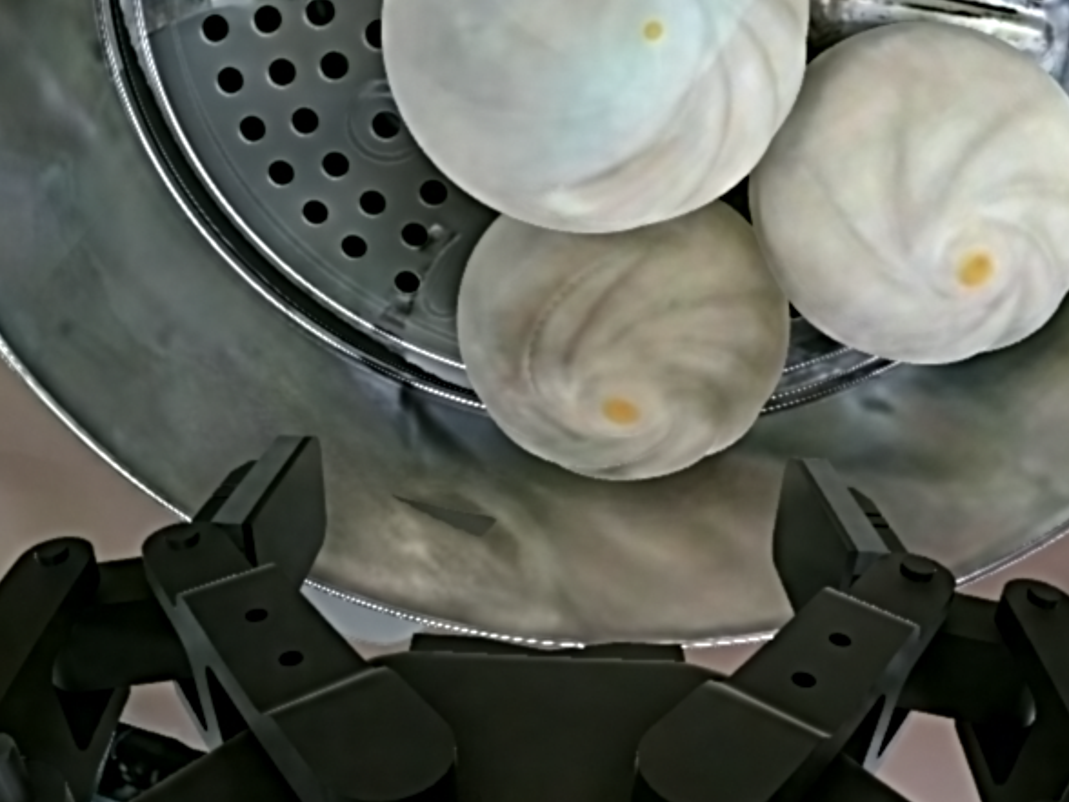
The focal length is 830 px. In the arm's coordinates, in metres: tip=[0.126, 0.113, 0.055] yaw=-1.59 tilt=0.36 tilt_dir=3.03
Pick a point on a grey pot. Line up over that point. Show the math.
Grey pot: at (139, 82)
Spot straight below the gripper: (561, 380)
Error right in the image ~ -0.107 m
Error up in the image ~ 0.055 m
Image right, in the arm's axes = (cos(yaw), sin(yaw)) = (cos(-1.59), sin(-1.59)) = (-0.019, -1.000)
Image up, in the arm's axes = (-sin(yaw), cos(yaw)) = (1.000, -0.019)
Move = error right * image right + error up * image up = -0.107 * (-0.019, -1.000) + 0.055 * (1.000, -0.019) = (0.057, 0.106) m
Target = tip + move = (0.126, 0.113) + (0.057, 0.106) = (0.183, 0.219) m
Length of the move = sqrt(0.057**2 + 0.106**2) = 0.120 m
Lined up before the move (within 0.02 m)? 0.120 >= 0.02, so no
